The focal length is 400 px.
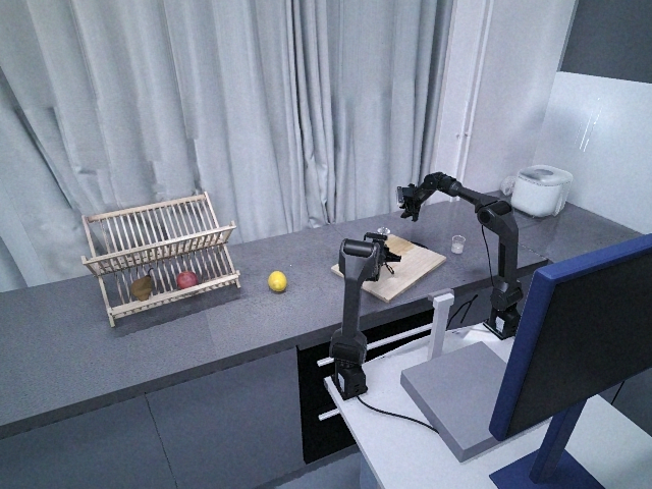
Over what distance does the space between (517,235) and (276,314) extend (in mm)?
795

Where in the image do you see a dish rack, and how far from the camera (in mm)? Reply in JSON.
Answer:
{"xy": [144, 258], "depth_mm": 1336}

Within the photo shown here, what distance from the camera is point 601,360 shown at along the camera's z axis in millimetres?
669

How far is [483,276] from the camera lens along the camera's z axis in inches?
58.57

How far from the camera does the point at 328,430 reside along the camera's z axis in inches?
61.57

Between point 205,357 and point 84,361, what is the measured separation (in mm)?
344

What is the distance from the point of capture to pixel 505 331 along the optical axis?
131.3 centimetres

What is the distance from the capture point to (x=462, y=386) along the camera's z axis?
1.102m

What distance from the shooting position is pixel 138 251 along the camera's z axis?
1.160m

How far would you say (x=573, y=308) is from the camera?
547 millimetres

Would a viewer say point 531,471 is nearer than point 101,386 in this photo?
Yes

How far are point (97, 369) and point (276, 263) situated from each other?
696 mm

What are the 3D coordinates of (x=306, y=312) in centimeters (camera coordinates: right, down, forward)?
(-6.6, 22.4, 131.8)

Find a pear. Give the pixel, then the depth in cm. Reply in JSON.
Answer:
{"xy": [137, 289], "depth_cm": 127.8}

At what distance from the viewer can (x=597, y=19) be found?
2207mm

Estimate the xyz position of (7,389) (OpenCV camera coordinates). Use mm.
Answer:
(-843, 384, 1055)

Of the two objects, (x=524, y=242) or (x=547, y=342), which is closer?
(x=547, y=342)

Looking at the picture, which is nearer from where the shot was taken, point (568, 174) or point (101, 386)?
point (101, 386)

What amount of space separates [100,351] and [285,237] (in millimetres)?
832

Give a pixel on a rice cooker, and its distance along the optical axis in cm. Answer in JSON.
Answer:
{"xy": [535, 185], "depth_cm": 183.9}
